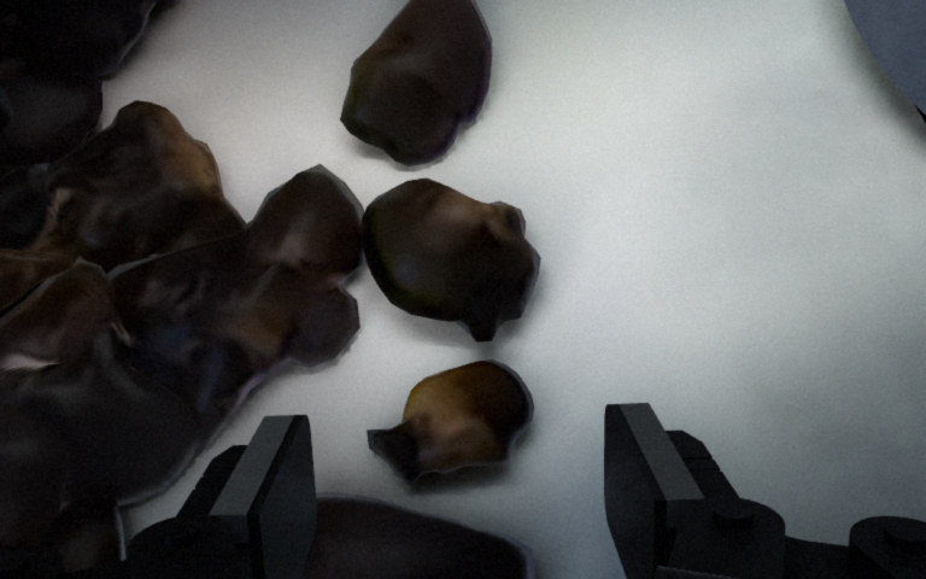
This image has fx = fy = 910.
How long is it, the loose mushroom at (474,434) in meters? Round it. 0.04 m.
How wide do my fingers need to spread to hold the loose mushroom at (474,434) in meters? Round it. roughly 0.02 m
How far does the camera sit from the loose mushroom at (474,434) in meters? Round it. I'd estimate 0.19 m.
